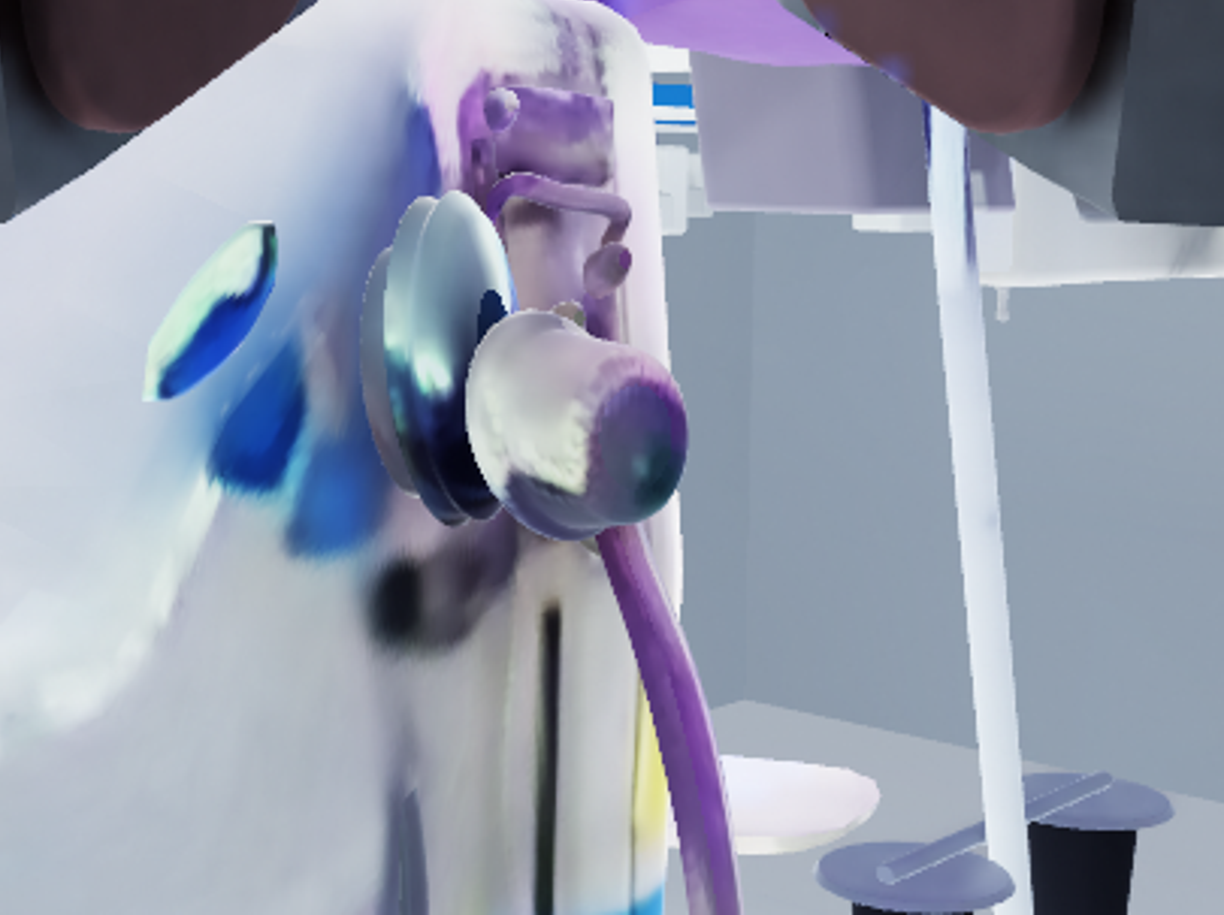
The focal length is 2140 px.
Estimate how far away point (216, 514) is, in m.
0.234
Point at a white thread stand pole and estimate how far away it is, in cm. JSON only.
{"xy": [1001, 732], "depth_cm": 103.1}
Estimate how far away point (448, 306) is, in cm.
24.2
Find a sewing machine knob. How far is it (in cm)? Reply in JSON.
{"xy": [548, 457], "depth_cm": 23.1}
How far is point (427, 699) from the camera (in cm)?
25.8
